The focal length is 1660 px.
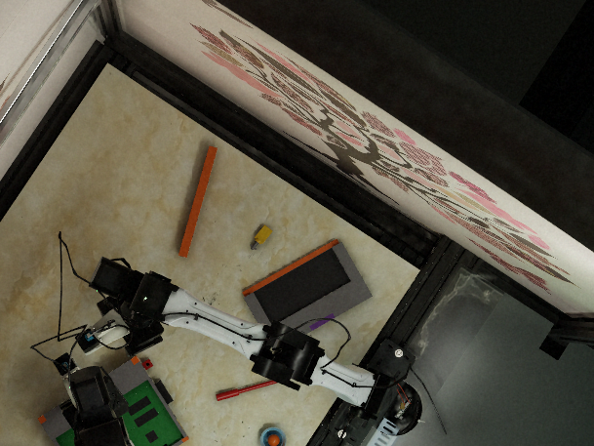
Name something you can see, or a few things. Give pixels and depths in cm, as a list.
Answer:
- bar [193,212]: 305.6 cm

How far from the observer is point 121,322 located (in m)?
2.871

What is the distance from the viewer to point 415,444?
3.083m

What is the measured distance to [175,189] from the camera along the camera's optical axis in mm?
3084

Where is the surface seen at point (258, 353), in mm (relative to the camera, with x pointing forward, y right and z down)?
(2673, -61, 210)

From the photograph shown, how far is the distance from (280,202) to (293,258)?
0.106 metres

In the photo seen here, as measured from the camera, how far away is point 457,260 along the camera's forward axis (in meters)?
3.114

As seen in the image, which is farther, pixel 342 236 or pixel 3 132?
pixel 342 236

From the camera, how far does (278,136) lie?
3.150 meters

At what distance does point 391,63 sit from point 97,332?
766mm

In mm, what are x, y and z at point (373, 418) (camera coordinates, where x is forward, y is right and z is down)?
(2974, 136, 349)

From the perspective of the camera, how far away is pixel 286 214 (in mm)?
3094

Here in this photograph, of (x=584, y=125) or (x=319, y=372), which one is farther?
(x=584, y=125)

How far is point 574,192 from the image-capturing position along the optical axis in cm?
246.6

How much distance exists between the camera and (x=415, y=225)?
315.6 cm

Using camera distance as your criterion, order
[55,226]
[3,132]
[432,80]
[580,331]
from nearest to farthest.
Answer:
[432,80], [3,132], [580,331], [55,226]

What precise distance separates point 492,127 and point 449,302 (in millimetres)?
765

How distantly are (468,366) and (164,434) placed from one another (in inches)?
22.77
